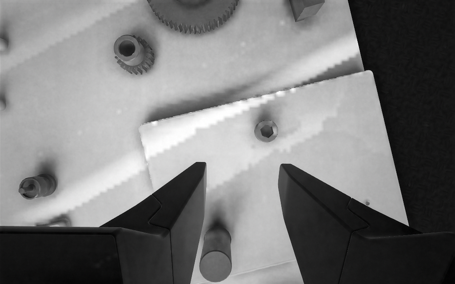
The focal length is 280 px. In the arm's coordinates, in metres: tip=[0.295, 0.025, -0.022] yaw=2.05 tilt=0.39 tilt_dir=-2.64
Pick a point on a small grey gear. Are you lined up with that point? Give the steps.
Small grey gear: at (135, 60)
Spot straight below the gripper: (235, 162)
Offset right in the image ≈ -0.061 m
Offset up in the image ≈ 0.061 m
Image right, in the arm's axes = (cos(yaw), sin(yaw)) = (cos(2.05), sin(2.05)) = (-0.461, 0.887)
Image up, in the arm's axes = (-sin(yaw), cos(yaw)) = (-0.887, -0.461)
Move = offset right × image right + offset up × image up = -0.061 × (-0.461, 0.887) + 0.061 × (-0.887, -0.461) = (-0.026, -0.082) m
Target = tip + move = (0.295, 0.025) + (-0.026, -0.082) = (0.269, -0.057) m
Length of the move = √((-0.026)² + (-0.082)²) = 0.086 m
Lined up (within 0.02 m)? 0.086 ≥ 0.02, so no
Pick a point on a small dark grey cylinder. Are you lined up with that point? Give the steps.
Small dark grey cylinder: at (44, 186)
Spot straight below the gripper: (235, 162)
Offset right in the image ≈ -0.118 m
Offset up in the image ≈ -0.017 m
Image right, in the arm's axes = (cos(yaw), sin(yaw)) = (cos(2.05), sin(2.05)) = (-0.461, 0.887)
Image up, in the arm's axes = (-sin(yaw), cos(yaw)) = (-0.887, -0.461)
Move = offset right × image right + offset up × image up = -0.118 × (-0.461, 0.887) + (-0.017) × (-0.887, -0.461) = (0.069, -0.097) m
Target = tip + move = (0.295, 0.025) + (0.069, -0.097) = (0.364, -0.072) m
Length of the move = √(0.069² + (-0.097)²) = 0.119 m
Lined up (within 0.02 m)? 0.119 ≥ 0.02, so no
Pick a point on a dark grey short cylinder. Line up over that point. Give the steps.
Dark grey short cylinder: at (217, 265)
Spot straight below the gripper: (235, 162)
Offset right in the image ≈ -0.010 m
Offset up in the image ≈ -0.048 m
Image right, in the arm's axes = (cos(yaw), sin(yaw)) = (cos(2.05), sin(2.05)) = (-0.461, 0.887)
Image up, in the arm's axes = (-sin(yaw), cos(yaw)) = (-0.887, -0.461)
Move = offset right × image right + offset up × image up = -0.010 × (-0.461, 0.887) + (-0.048) × (-0.887, -0.461) = (0.047, 0.013) m
Target = tip + move = (0.295, 0.025) + (0.047, 0.013) = (0.342, 0.038) m
Length of the move = √(0.047² + 0.013²) = 0.049 m
Lined up before moving (within 0.02 m)? 0.049 ≥ 0.02, so no
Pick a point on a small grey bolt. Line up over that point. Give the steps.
Small grey bolt: at (261, 133)
Spot straight below the gripper: (235, 162)
Offset right in the image ≈ 0.014 m
Offset up in the image ≈ 0.018 m
Image right, in the arm's axes = (cos(yaw), sin(yaw)) = (cos(2.05), sin(2.05)) = (-0.461, 0.887)
Image up, in the arm's axes = (-sin(yaw), cos(yaw)) = (-0.887, -0.461)
Move = offset right × image right + offset up × image up = 0.014 × (-0.461, 0.887) + 0.018 × (-0.887, -0.461) = (-0.022, 0.004) m
Target = tip + move = (0.295, 0.025) + (-0.022, 0.004) = (0.273, 0.029) m
Length of the move = √((-0.022)² + 0.004²) = 0.022 m
Lined up before moving (within 0.02 m)? 0.022 ≥ 0.02, so no
